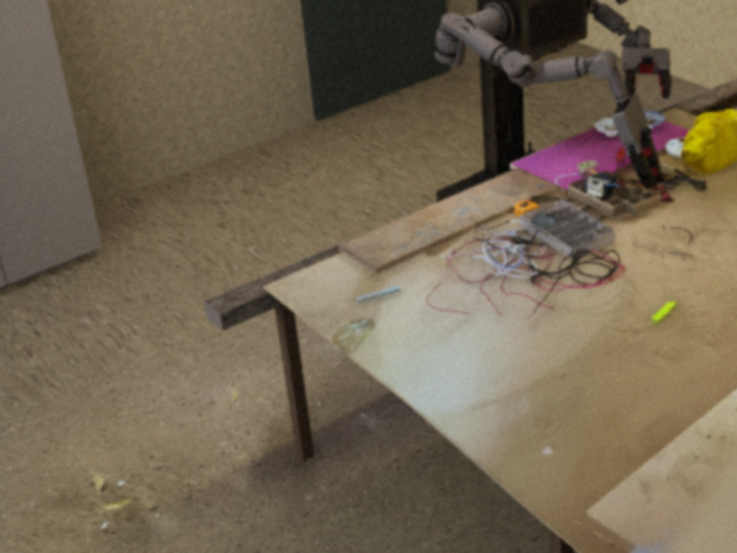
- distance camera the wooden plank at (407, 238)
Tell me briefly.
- Approximately 414 cm.
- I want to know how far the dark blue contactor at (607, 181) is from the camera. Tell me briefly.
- I'd estimate 419 cm.
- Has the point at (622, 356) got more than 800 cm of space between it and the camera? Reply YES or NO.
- NO
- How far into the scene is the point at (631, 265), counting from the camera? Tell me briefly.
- Maybe 393 cm.
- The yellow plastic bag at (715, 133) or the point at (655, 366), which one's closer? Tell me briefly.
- The nearer one is the point at (655, 366).
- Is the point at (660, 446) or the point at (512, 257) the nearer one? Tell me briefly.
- the point at (660, 446)
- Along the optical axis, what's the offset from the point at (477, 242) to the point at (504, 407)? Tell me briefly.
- Around -74 cm, I think.
